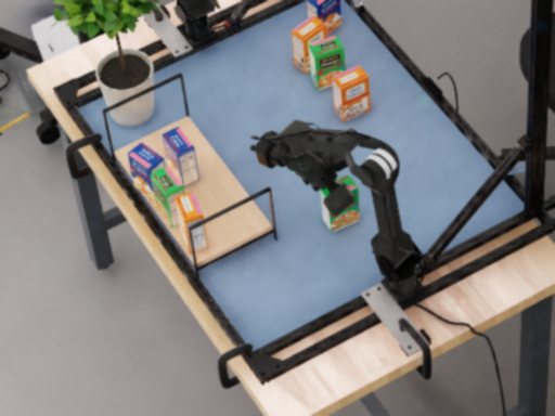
The estimated depth of the blue cereal box seen at (180, 159) from the camera is 14.9 feet.
The distance between the lens and the orange cereal box seen at (345, 93) is 15.4 feet.
The camera sees point (57, 278) at a depth of 18.0 feet.
The wooden shelf seen at (232, 205) lies at a distance from the orange cereal box seen at (345, 93) of about 1.5 feet.
